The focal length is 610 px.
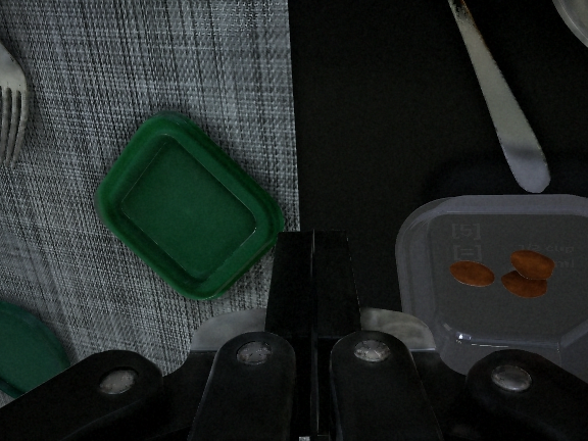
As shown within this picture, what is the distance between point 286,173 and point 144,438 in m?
0.22

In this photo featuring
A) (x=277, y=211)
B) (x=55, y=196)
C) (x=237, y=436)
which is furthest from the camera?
(x=55, y=196)

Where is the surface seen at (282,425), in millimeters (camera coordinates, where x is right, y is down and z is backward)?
(-1, 25, -76)

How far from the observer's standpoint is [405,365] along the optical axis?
0.277ft

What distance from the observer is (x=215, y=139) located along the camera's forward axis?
297mm

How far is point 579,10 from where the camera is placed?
165 mm

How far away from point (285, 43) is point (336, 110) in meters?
0.04

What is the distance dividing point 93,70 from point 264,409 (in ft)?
0.87

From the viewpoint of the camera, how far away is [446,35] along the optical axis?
238mm

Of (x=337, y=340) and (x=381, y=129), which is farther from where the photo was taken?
(x=381, y=129)

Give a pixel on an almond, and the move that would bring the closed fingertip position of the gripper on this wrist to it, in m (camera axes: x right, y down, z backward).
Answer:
[534, 264], offset (0.098, 0.008, -0.125)

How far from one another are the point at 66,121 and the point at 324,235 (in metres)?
0.24

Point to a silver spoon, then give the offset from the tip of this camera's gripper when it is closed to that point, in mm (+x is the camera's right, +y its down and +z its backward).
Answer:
[531, 168], offset (92, -32, -112)

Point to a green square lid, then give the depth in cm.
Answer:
(206, 235), 32.3 cm

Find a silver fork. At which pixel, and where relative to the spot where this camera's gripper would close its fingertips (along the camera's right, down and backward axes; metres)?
(7,74), offset (-0.153, -0.087, -0.190)

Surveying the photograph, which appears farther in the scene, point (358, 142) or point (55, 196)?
point (55, 196)

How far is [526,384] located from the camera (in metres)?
0.08

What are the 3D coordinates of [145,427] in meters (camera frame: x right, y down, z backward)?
(-0.020, 0.028, -0.083)

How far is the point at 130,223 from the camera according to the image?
34.0cm

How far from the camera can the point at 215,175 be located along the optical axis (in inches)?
11.73

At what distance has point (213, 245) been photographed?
12.76 inches
